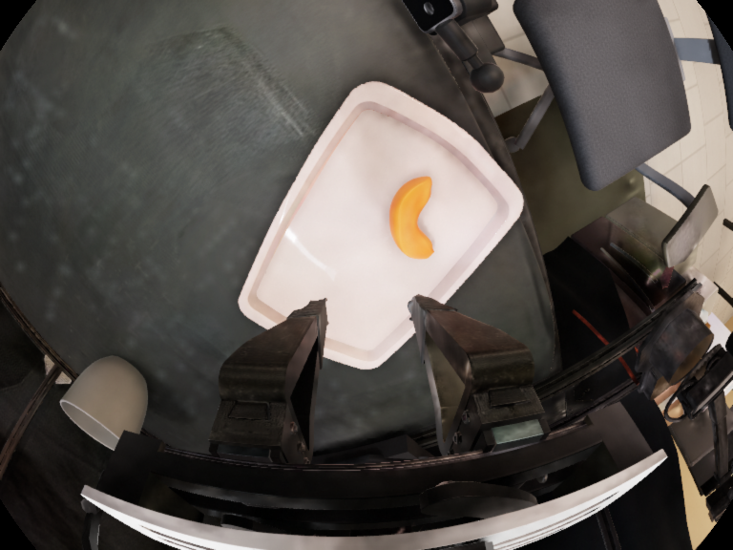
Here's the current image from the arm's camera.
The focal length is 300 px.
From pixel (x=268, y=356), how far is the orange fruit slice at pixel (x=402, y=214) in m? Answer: The distance is about 0.134 meters.
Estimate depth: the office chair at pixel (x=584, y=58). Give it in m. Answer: Somewhere near 0.354 meters.
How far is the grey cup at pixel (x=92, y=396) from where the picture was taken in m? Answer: Around 0.226 meters.
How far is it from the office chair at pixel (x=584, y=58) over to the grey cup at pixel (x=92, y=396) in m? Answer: 0.956 meters or so.
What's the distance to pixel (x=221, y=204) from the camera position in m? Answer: About 0.204 meters.
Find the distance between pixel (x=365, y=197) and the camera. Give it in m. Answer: About 0.203 meters.
